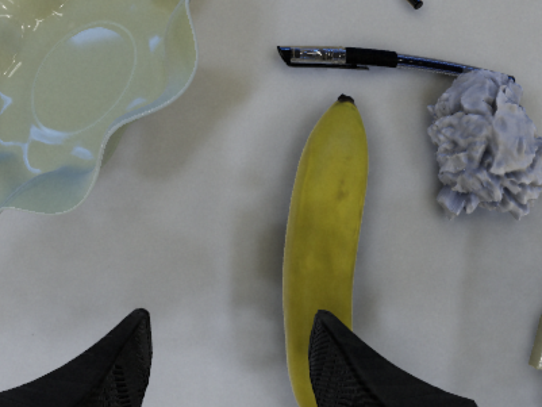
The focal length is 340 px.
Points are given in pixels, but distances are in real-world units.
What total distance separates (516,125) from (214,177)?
0.523 ft

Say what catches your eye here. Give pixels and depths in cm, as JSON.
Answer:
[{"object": "crumpled paper", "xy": [476, 157], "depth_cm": 14.4}, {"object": "blue gel pen", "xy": [441, 66], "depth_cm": 17.2}]

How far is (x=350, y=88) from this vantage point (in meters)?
0.182

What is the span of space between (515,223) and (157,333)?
0.222 m

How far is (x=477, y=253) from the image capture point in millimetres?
167

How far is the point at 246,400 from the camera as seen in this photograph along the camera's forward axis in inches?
6.54

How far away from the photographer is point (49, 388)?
0.170 feet

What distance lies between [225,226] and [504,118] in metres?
0.154

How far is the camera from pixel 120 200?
0.607ft

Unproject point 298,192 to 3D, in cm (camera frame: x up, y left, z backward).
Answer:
(0.5, -1.2, -14.9)

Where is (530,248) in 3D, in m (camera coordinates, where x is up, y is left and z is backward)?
(-0.021, -0.160, -0.164)

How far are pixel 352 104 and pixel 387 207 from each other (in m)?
0.056

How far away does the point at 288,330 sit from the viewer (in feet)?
0.461

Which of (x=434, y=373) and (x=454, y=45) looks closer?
(x=434, y=373)

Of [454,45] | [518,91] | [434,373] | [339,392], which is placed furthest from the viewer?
[454,45]

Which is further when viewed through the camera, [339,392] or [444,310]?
[444,310]

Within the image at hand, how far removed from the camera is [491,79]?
0.145m

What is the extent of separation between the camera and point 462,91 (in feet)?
0.492
